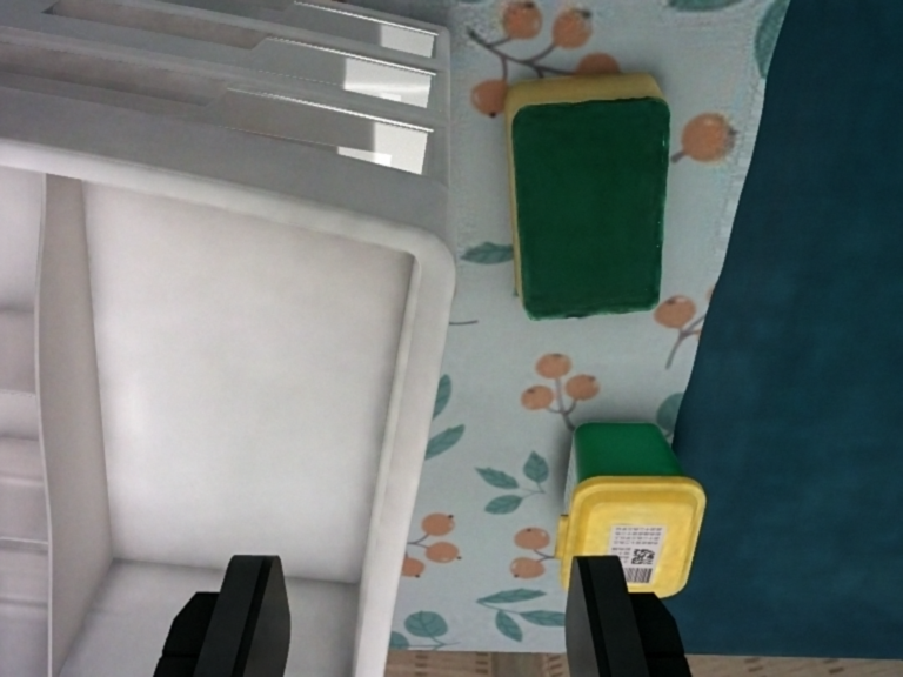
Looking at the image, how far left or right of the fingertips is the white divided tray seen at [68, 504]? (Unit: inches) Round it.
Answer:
Left by 4 inches
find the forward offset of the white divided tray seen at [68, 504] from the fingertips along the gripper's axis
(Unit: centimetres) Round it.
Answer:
~7 centimetres
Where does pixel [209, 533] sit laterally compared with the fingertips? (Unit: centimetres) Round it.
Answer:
Left by 7 centimetres
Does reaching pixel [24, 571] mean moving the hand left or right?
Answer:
Left
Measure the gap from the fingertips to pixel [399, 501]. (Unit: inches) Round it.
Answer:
~3 inches
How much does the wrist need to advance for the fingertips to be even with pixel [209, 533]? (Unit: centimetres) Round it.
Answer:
~10 centimetres
